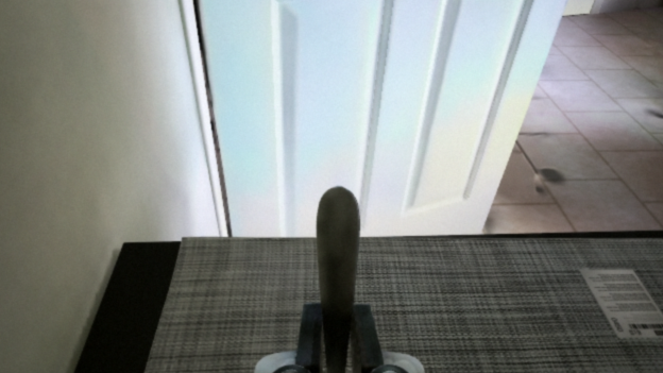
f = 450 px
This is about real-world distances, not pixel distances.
point (x=106, y=334) → point (x=633, y=372) length = 356 millimetres
point (x=623, y=301) depth value = 343 millimetres
point (x=104, y=317) distance to camera = 317 millimetres
camera range to point (x=633, y=372) = 300 millimetres
distance from point (x=405, y=314) to point (x=104, y=317) = 215 millimetres
